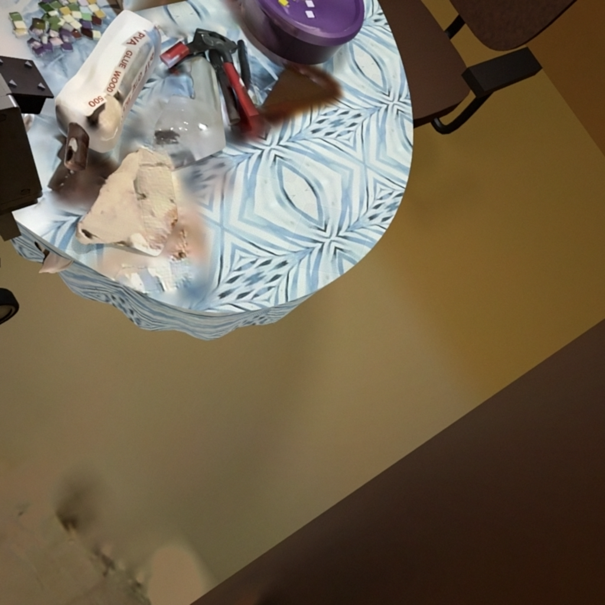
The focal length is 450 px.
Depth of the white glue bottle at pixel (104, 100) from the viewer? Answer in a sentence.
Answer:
The camera's distance to the white glue bottle at pixel (104, 100) comes out to 21.1 inches.
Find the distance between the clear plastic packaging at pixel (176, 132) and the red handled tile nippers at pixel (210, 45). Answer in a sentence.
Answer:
distance from the clear plastic packaging at pixel (176, 132) to the red handled tile nippers at pixel (210, 45) is roughly 6.7 inches
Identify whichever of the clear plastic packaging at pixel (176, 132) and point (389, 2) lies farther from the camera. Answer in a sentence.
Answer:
Of the clear plastic packaging at pixel (176, 132) and point (389, 2), the camera is farther from point (389, 2).
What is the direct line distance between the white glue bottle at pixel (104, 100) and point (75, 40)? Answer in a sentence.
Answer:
In the real scene, the white glue bottle at pixel (104, 100) and point (75, 40) are separated by 6.5 inches, point to point.
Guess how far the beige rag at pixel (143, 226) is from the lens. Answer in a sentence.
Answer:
As far as I can tell, the beige rag at pixel (143, 226) is 22.5 inches from the camera.
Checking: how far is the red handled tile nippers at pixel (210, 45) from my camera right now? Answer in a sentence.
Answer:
The depth of the red handled tile nippers at pixel (210, 45) is 27.0 inches.
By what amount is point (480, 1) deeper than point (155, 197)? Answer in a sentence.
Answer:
Behind point (155, 197), at a greater camera distance, sits point (480, 1), by 27.1 inches.
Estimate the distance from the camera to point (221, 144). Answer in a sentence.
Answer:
Point (221, 144) sits 25.4 inches from the camera.
